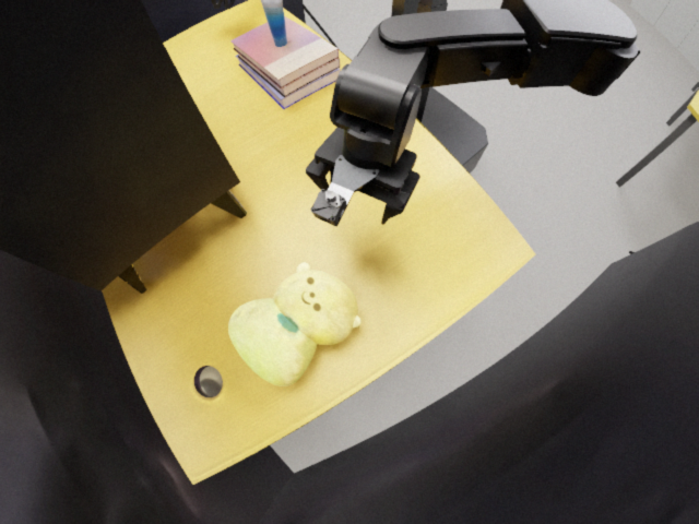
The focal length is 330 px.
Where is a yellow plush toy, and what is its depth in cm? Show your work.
Pixel: (308, 307)
Edge pixels: (245, 363), (340, 280)
Span in the image = sqrt((340 - 245)^2 + (363 - 280)^2) = 126 px
Real span ≈ 19.1 cm
Depth = focal length * real span / span in the image = 330 * 19.1 / 126 = 50.0 cm
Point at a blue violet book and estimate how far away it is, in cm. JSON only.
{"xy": [334, 74], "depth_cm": 70.4}
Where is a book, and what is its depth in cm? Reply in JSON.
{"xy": [285, 62], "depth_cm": 62.9}
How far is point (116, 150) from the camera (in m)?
0.298
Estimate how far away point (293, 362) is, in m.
0.459
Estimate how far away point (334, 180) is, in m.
0.326
